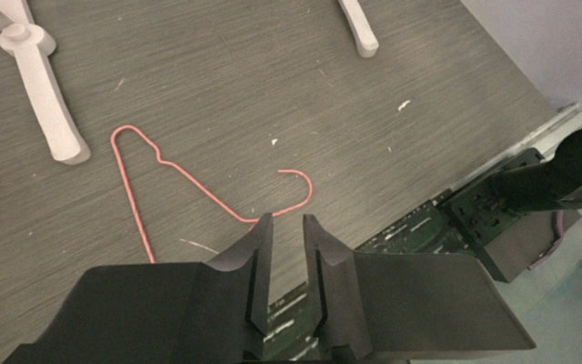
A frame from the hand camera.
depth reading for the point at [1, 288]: 22.4 cm
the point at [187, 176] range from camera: 27.1 cm
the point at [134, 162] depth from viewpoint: 27.3 cm
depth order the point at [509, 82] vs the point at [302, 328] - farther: The point at [509, 82]
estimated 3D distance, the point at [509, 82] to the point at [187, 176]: 60.3 cm
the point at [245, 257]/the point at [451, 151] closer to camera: The point at [245, 257]
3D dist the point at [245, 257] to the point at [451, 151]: 39.5 cm
